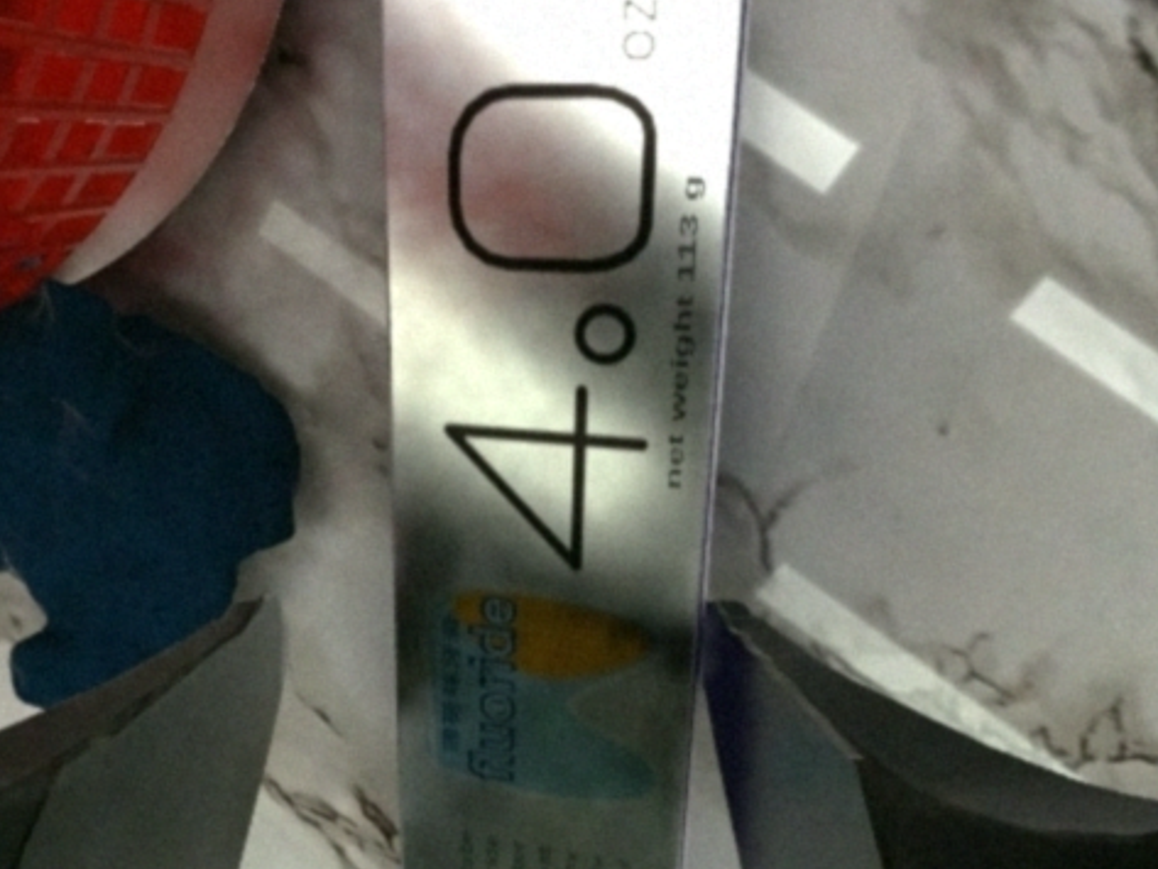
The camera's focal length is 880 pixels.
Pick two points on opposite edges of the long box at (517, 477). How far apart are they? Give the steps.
Actual span: about 4.6 cm
Edge pixels: (392, 477), (714, 477)
Span in the image = 714 - 392 = 322 px
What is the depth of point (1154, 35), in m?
0.13
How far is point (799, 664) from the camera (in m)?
0.11
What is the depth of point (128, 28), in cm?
15.9
